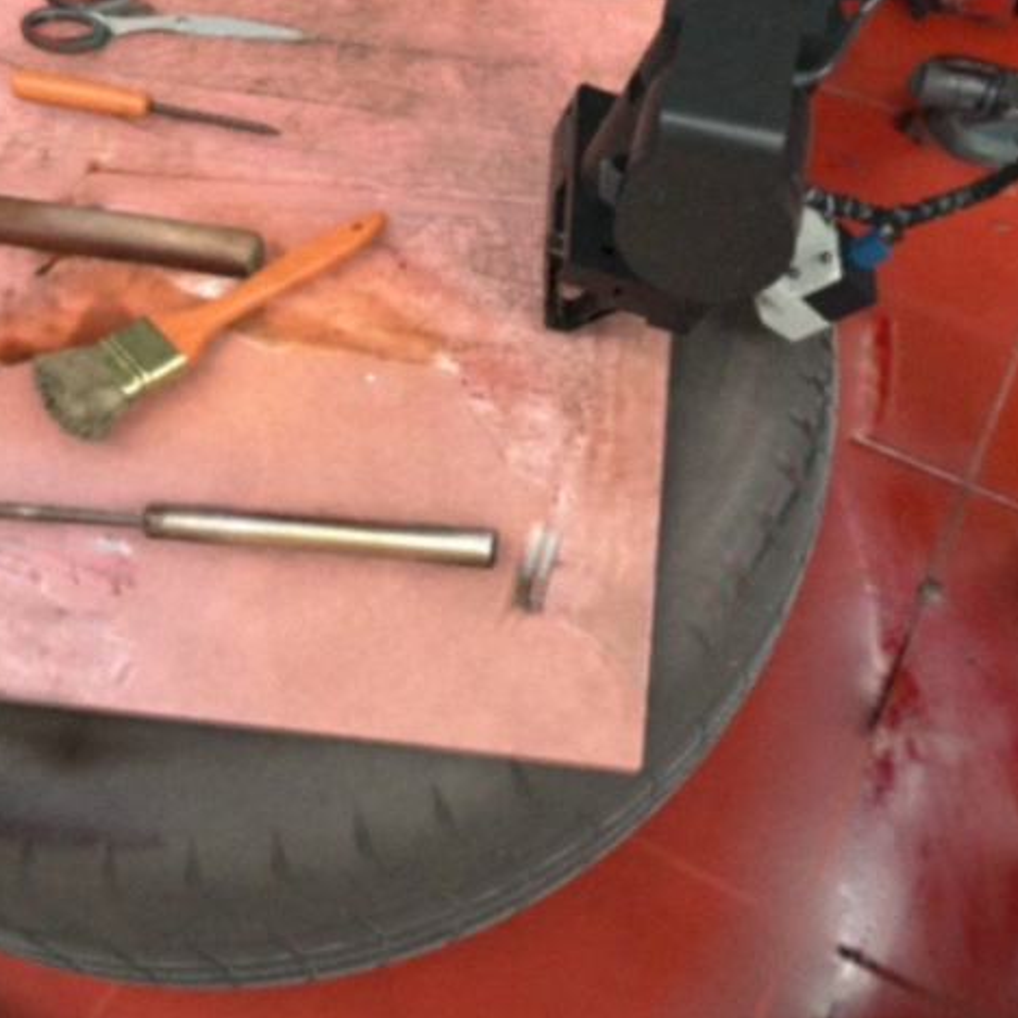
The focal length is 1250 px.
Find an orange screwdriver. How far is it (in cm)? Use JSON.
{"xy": [75, 92], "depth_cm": 65.0}
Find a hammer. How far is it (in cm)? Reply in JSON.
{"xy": [16, 222], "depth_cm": 59.9}
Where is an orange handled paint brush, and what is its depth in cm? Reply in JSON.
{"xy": [107, 366], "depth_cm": 55.3}
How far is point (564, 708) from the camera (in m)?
0.490
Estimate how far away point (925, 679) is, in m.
0.729
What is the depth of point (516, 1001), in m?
0.636
